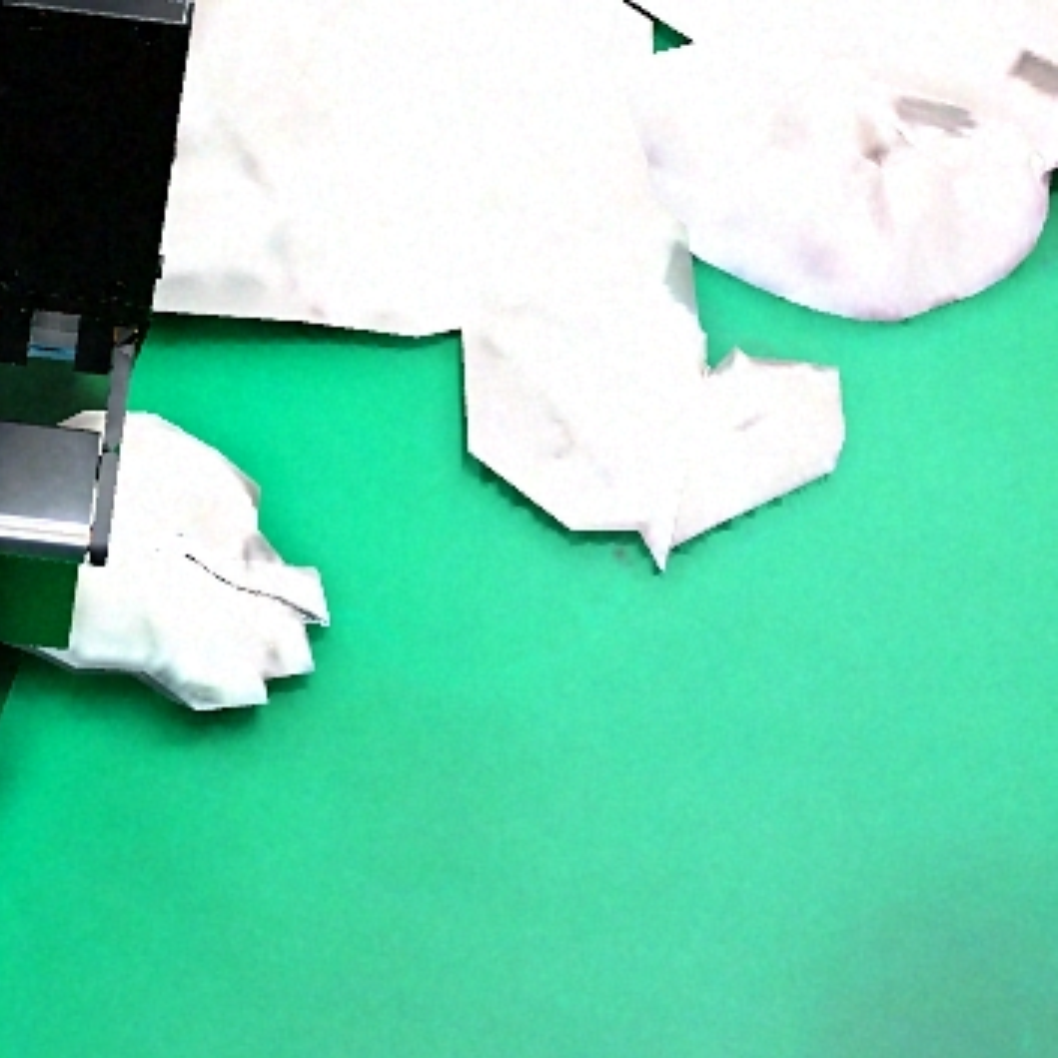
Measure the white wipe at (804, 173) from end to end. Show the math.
Real size ≈ 10.6 cm
Edges: (627, 102), (1021, 260)
Size in pixels = √((1021 − 627)² + (260 − 102)²) = 424 px
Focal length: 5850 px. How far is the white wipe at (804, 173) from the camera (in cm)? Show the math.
Distance from the camera = focal length × real size / size in pixels = 5850 × 10.6 / 424 = 146.2 cm
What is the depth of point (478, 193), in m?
1.448
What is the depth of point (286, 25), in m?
1.469
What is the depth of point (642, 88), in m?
1.478
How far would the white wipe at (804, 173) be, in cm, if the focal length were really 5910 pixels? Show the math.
Distance from the camera = focal length × real size / size in pixels = 5910 × 10.6 / 424 = 147.8 cm
